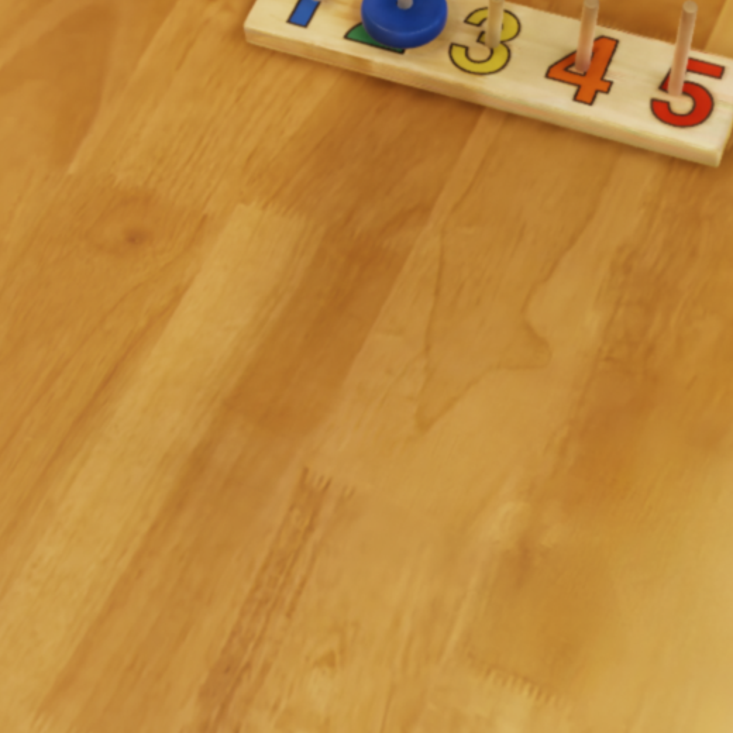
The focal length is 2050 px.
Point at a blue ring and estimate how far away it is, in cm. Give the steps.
Location: (423, 24)
Opposite edges: (361, 11), (448, 11)
Span in pixels = 448 − 361 = 87 px
Actual span ≈ 3.8 cm
Depth = focal length × actual span ÷ span in pixels = 2050 × 3.8 ÷ 87 = 89.5 cm
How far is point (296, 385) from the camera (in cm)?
80.6
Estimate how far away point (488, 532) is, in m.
0.762
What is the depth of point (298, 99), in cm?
89.9
